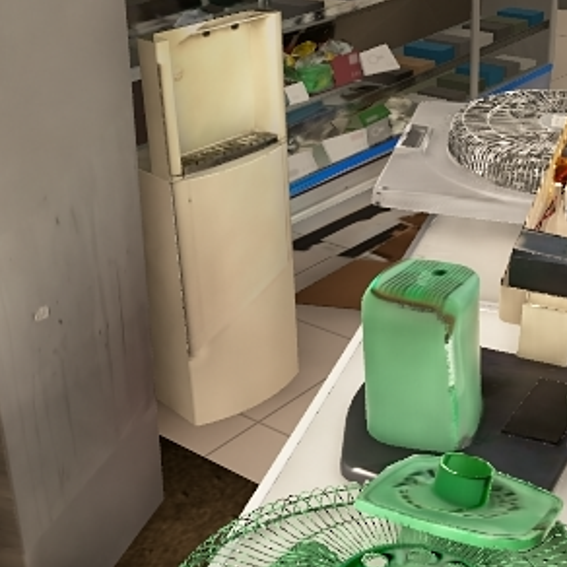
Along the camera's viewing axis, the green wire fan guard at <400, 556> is 27.7 in out.
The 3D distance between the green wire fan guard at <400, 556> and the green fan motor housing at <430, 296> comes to 9.7 in.
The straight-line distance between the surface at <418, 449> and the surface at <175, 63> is 46.4 in.
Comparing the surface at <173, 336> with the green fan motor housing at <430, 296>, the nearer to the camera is the green fan motor housing at <430, 296>.
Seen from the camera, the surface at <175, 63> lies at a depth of 75.1 in.
